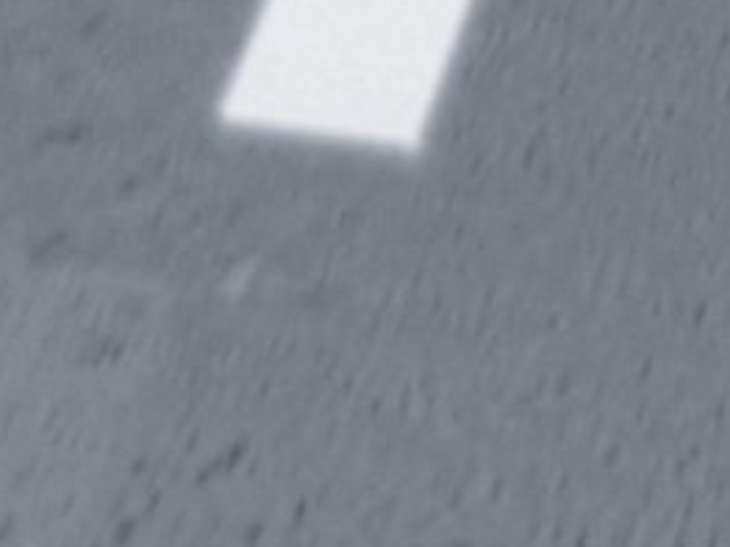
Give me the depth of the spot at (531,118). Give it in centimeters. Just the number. 44.1
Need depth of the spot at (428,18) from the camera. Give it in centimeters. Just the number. 45.6
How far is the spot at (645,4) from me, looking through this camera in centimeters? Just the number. 45.5
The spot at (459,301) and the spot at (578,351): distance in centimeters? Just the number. 1.8
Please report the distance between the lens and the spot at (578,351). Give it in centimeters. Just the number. 41.2
